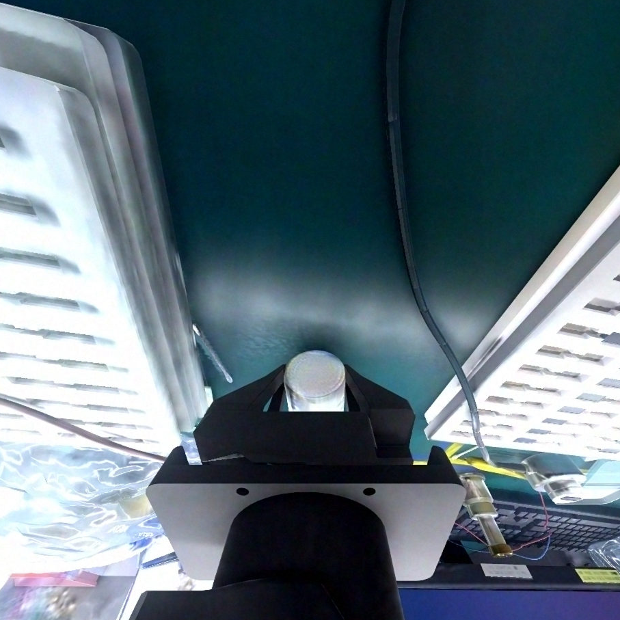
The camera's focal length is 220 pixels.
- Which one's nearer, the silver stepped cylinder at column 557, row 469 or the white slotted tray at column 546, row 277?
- The white slotted tray, it seems.
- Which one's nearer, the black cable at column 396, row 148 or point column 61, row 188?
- Point column 61, row 188, it seems.
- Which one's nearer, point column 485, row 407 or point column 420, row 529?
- Point column 420, row 529, it seems.
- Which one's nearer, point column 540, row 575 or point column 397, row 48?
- Point column 397, row 48, it seems.
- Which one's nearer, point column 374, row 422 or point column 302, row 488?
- Point column 302, row 488, it seems.
